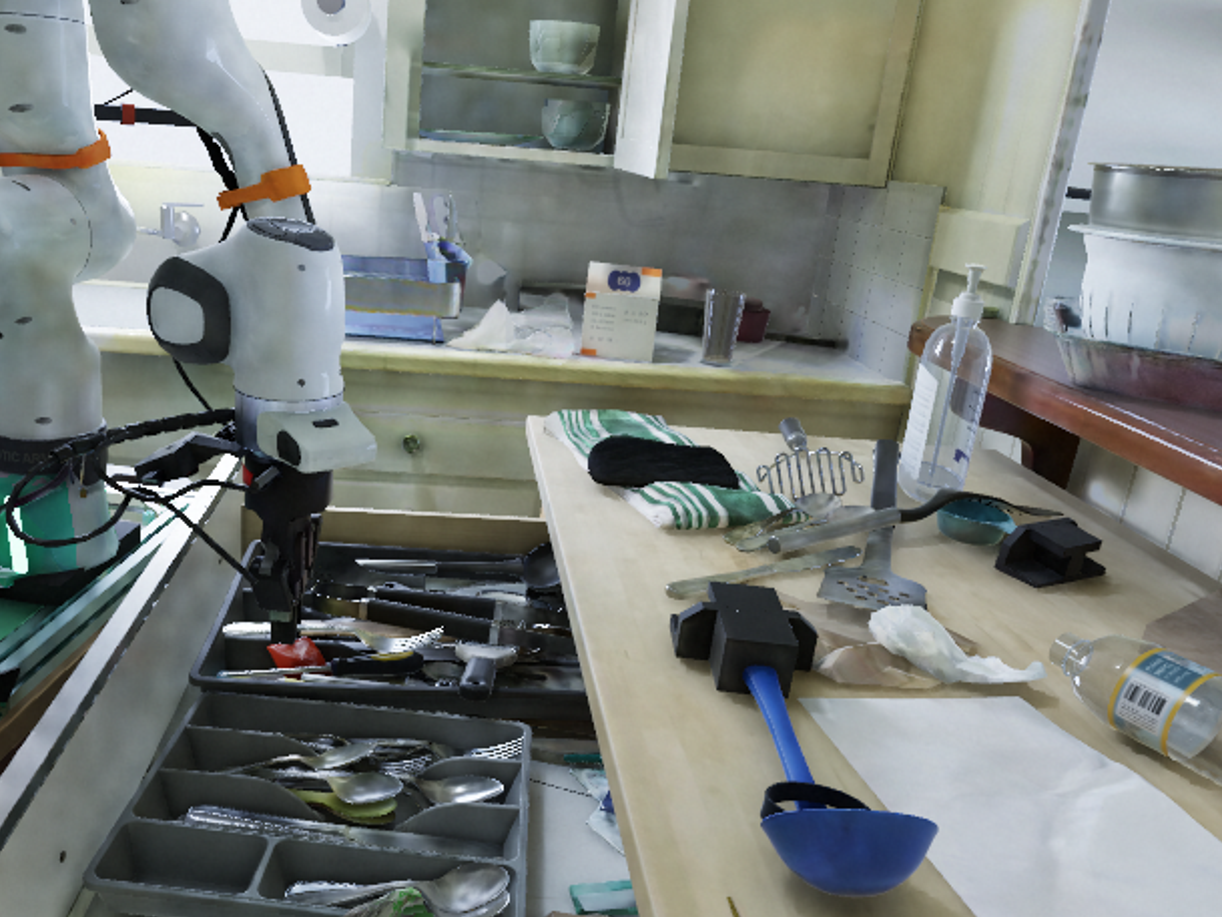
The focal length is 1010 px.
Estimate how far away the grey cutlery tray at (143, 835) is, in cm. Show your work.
Real span ~ 30.9 cm
Edges: (132, 796), (527, 843)
Span in pixels = sqrt((527 - 132)**2 + (843 - 796)**2) = 398 px
Distance from the camera = focal length * real span / span in pixels = 1010 * 30.9 / 398 = 78.4 cm
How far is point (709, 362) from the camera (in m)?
1.876
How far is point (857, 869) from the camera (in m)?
0.492
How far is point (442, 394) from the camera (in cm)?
177.6
